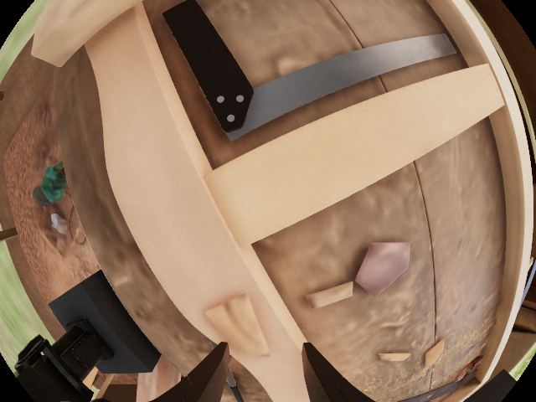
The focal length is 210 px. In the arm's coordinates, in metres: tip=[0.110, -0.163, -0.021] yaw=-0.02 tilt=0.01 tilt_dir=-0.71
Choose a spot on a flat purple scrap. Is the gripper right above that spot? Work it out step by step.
Flat purple scrap: pixel (378, 260)
Where the gripper would land: (265, 326)
Offset right in the image ≈ 0.086 m
Offset up in the image ≈ 0.032 m
Image right, in the arm's axes = (cos(yaw), sin(yaw)) = (cos(-0.02), sin(-0.02)) = (1.000, -0.020)
Image up, in the arm's axes = (-sin(yaw), cos(yaw)) = (0.020, 1.000)
Move = offset right * image right + offset up * image up = 0.086 * (1.000, -0.020) + 0.032 * (0.020, 1.000) = (0.087, 0.030) m
Goal = tip + move = (0.110, -0.163) + (0.087, 0.030) = (0.197, -0.133) m
Distance to move = sqrt(0.087^2 + 0.030^2) = 0.092 m
Lined up (within 0.02 m)? 0.092 >= 0.02, so no
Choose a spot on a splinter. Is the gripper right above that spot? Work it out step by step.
Splinter: pixel (341, 293)
Where the gripper would land: (265, 326)
Offset right in the image ≈ 0.059 m
Offset up in the image ≈ 0.004 m
Image right, in the arm's axes = (cos(yaw), sin(yaw)) = (cos(-0.02), sin(-0.02)) = (1.000, -0.020)
Image up, in the arm's axes = (-sin(yaw), cos(yaw)) = (0.020, 1.000)
Move = offset right * image right + offset up * image up = 0.059 * (1.000, -0.020) + 0.004 * (0.020, 1.000) = (0.059, 0.003) m
Goal = tip + move = (0.110, -0.163) + (0.059, 0.003) = (0.169, -0.160) m
Distance to move = sqrt(0.059^2 + 0.003^2) = 0.059 m
Lined up (within 0.02 m)? 0.059 >= 0.02, so no
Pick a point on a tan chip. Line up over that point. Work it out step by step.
Tan chip: pixel (245, 330)
Where the gripper would land: (265, 326)
Offset right in the image ≈ -0.012 m
Offset up in the image ≈ 0.001 m
Image right, in the arm's axes = (cos(yaw), sin(yaw)) = (cos(-0.02), sin(-0.02)) = (1.000, -0.020)
Image up, in the arm's axes = (-sin(yaw), cos(yaw)) = (0.020, 1.000)
Move = offset right * image right + offset up * image up = -0.012 * (1.000, -0.020) + 0.001 * (0.020, 1.000) = (-0.012, 0.001) m
Goal = tip + move = (0.110, -0.163) + (-0.012, 0.001) = (0.098, -0.162) m
Distance to move = sqrt((-0.012)^2 + 0.001^2) = 0.012 m
Already lined up (within 0.02 m)? 0.012 < 0.02, so yes
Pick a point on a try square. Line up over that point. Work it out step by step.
Try square: pixel (313, 79)
Where the gripper would land: (265, 326)
Offset right in the image ≈ 0.034 m
Offset up in the image ≈ 0.162 m
Image right, in the arm's axes = (cos(yaw), sin(yaw)) = (cos(-0.02), sin(-0.02)) = (1.000, -0.020)
Image up, in the arm's axes = (-sin(yaw), cos(yaw)) = (0.020, 1.000)
Move = offset right * image right + offset up * image up = 0.034 * (1.000, -0.020) + 0.162 * (0.020, 1.000) = (0.037, 0.161) m
Goal = tip + move = (0.110, -0.163) + (0.037, 0.161) = (0.147, -0.002) m
Distance to move = sqrt(0.037^2 + 0.161^2) = 0.165 m
Already lined up (within 0.02 m)? 0.165 >= 0.02, so no
